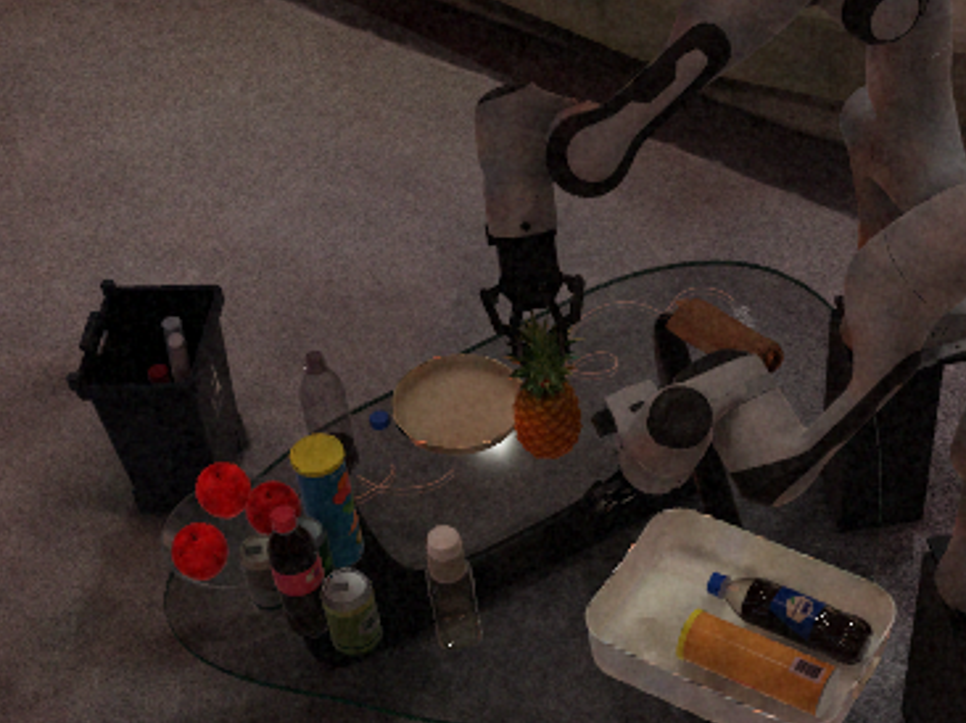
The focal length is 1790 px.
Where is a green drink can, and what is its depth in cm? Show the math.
Location: (357, 605)
Opposite edges: (340, 570), (361, 654)
Size in the image = sqrt((361 - 340)^2 + (654 - 570)^2) = 87 px
Real size ≈ 11.8 cm
Depth = focal length * real size / size in the image = 1790 * 11.8 / 87 = 242.8 cm
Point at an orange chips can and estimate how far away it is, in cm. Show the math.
Location: (748, 650)
Opposite edges: (688, 633), (833, 695)
Size in the image = sqrt((833 - 688)^2 + (695 - 633)^2) = 158 px
Real size ≈ 19.9 cm
Depth = focal length * real size / size in the image = 1790 * 19.9 / 158 = 225.4 cm
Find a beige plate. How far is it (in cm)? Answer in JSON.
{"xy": [455, 389], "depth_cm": 269.2}
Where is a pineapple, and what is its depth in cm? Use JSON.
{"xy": [552, 439], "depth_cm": 237.9}
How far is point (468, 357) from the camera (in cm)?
271.4
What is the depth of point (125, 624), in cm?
293.3
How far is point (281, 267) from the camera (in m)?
3.486
